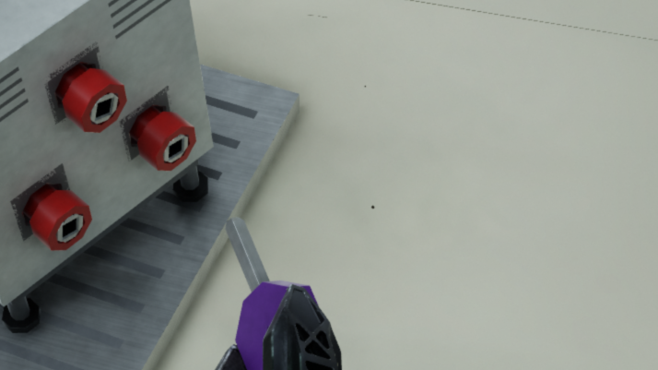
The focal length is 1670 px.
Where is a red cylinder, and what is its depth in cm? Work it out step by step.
Pixel: (65, 218)
Edges: (36, 237), (75, 194)
Size in the image = sqrt((75 - 36)**2 + (237 - 194)**2) = 58 px
Real size ~ 2.4 cm
Depth = focal length * real size / size in the image = 1670 * 2.4 / 58 = 69.1 cm
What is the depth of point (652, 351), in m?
0.742
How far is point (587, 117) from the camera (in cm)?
81.8
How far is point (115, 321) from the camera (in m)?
0.736
